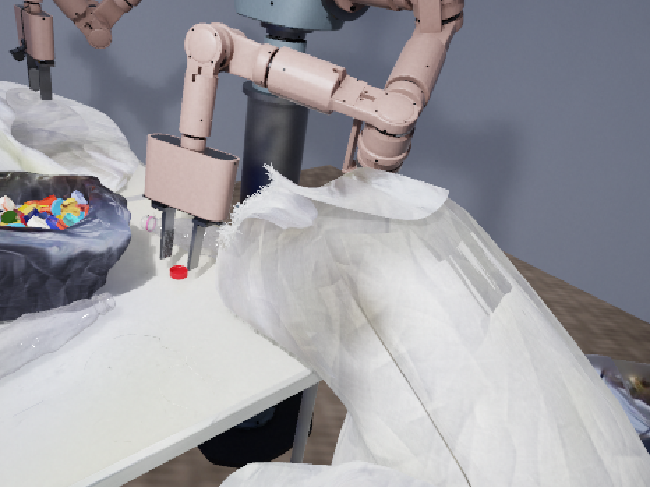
How much distance separates the camera from the point at (x=264, y=270)? Give it in cm. Round it. Format: JSON
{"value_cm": 66}
How much distance separates the camera from the point at (x=389, y=303)? Give it in cm. Round it. Format: JSON
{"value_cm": 56}
How much distance separates the camera from the point at (x=209, y=109)? Give it in cm. Round it. Format: JSON
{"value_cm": 73}
How much distance separates the camera from the clear plastic bottle at (x=4, y=360)? Give it in cm. Round it. Format: JSON
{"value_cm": 57}
How much distance separates the camera from the point at (x=207, y=91)? Give it in cm. Round it. Format: JSON
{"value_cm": 72}
How much distance separates the camera from the point at (x=454, y=314)? Give it in cm. Round it. Format: JSON
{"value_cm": 55}
